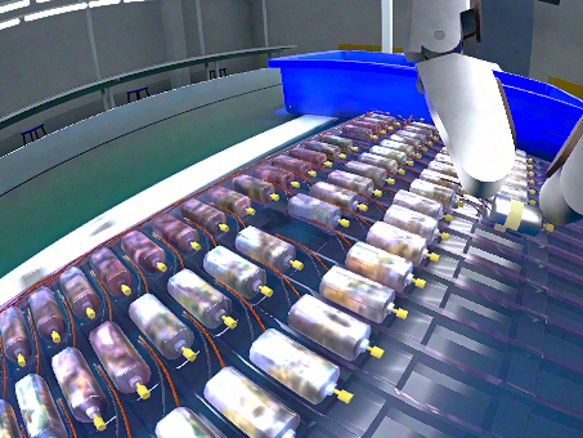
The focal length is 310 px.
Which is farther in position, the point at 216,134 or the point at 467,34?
the point at 216,134

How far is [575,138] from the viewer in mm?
72

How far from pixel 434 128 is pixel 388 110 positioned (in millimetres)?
109

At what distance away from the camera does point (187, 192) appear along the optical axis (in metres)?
0.220

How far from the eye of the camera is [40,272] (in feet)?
0.478

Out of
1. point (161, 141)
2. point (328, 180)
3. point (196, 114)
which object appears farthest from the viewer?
point (196, 114)

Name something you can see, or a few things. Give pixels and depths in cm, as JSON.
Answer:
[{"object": "silver motor", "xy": [255, 249], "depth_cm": 11.6}, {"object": "small silver cylinder", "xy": [515, 214], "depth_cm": 10.1}]

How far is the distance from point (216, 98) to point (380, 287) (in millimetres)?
551

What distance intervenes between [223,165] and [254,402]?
221mm

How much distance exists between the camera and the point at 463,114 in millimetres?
93

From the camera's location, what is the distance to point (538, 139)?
263 millimetres

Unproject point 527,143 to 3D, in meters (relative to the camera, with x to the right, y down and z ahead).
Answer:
(0.266, -0.085, 0.273)

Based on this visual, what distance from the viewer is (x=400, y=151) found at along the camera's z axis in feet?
0.650

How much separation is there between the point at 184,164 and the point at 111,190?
73 mm

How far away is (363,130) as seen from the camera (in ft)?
0.752

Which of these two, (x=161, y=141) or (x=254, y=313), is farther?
(x=161, y=141)

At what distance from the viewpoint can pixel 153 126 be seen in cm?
41.8

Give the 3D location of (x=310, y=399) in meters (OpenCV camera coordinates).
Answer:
(0.005, 0.045, 0.068)
